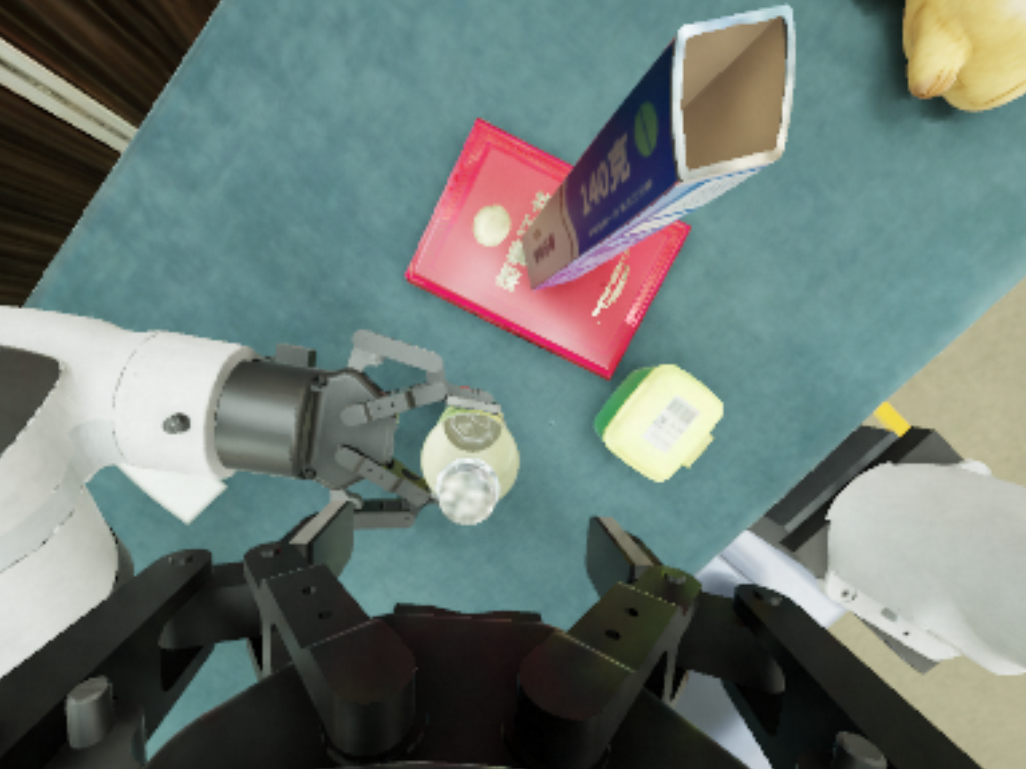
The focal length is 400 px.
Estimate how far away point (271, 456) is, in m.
0.236
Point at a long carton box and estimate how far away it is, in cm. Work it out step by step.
Pixel: (695, 105)
Edge pixels: (538, 211), (795, 53)
Apparent span = √((795 − 538)² + (211 − 53)²) = 302 px
Real span ≈ 15.5 cm
Distance = focal length × real span ÷ apparent span = 400 × 15.5 ÷ 302 = 20.5 cm
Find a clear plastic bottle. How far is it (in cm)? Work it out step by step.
Pixel: (464, 435)
Edge pixels: (420, 450), (519, 454)
Apparent span = √((519 − 420)² + (454 − 450)²) = 99 px
Real span ≈ 6.0 cm
Distance = focal length × real span ÷ apparent span = 400 × 6.0 ÷ 99 = 24.2 cm
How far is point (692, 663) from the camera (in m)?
0.093
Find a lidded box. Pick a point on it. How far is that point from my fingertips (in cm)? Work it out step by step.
Where the fingertips would meet: pixel (469, 530), depth ≈ 15.1 cm
Lidded box: pixel (641, 424), depth ≈ 33.3 cm
Ahead = object depth − fingertip depth = 33.3 − 15.1 = 18.2 cm
Right of the fingertips ≈ 14.8 cm
Down from the fingertips ≈ -3.4 cm
Total distance = √(ahead² + right² + down²) = √(18.2² + 14.8² + (-3.4)²) = 23.7 cm
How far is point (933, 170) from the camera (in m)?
0.357
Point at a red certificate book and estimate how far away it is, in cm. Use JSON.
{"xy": [507, 172], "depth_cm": 35.7}
